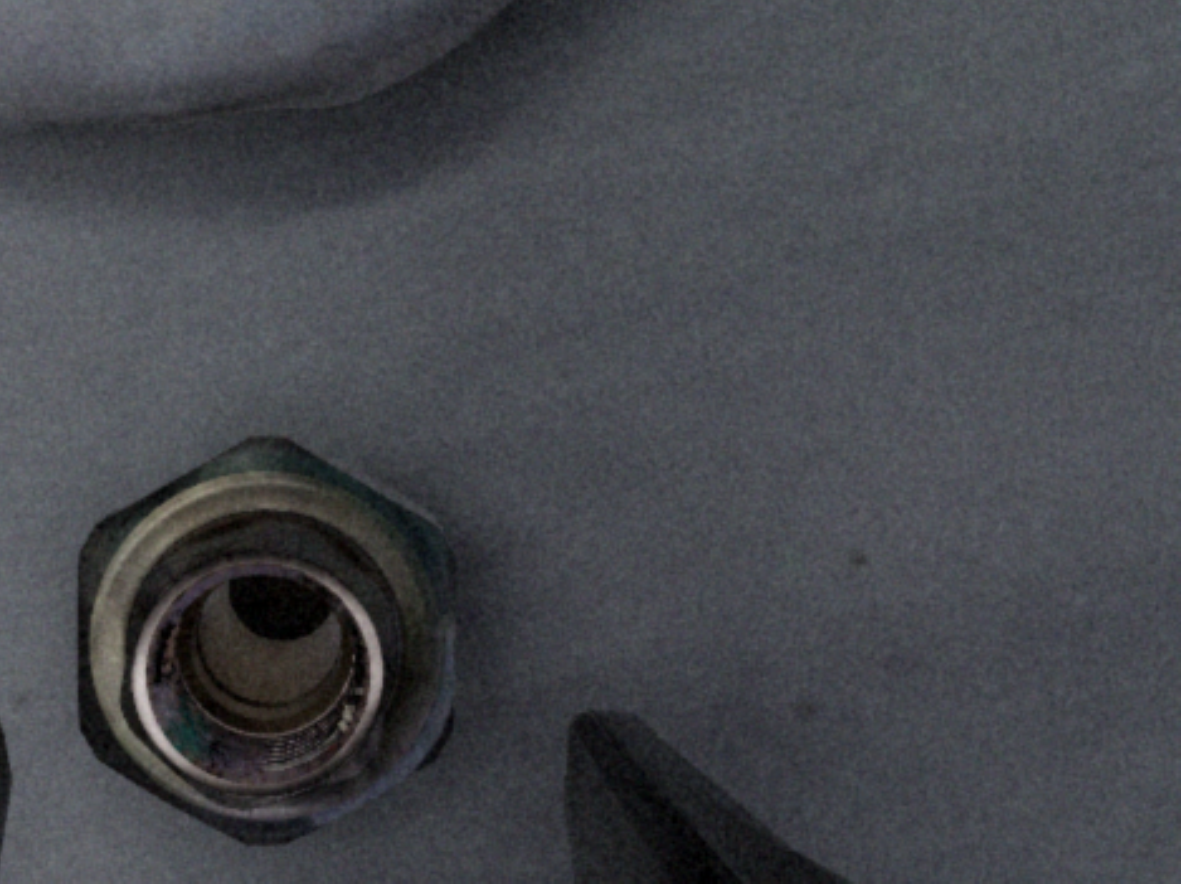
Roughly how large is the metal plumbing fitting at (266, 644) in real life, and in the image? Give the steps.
Actual size ≈ 4.4 cm
Edges: (266, 430), (266, 846)
Size in the image = 846 - 430 = 416 px
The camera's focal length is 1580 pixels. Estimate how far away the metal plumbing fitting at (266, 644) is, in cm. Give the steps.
Distance = focal length × actual size / size in the image = 1580 × 4.4 / 416 = 16.7 cm
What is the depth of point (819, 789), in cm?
20.5
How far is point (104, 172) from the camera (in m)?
0.20
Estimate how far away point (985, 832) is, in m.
0.21
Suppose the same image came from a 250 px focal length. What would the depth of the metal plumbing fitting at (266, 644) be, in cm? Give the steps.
Distance = focal length × actual size / size in the image = 250 × 4.4 / 416 = 2.6 cm
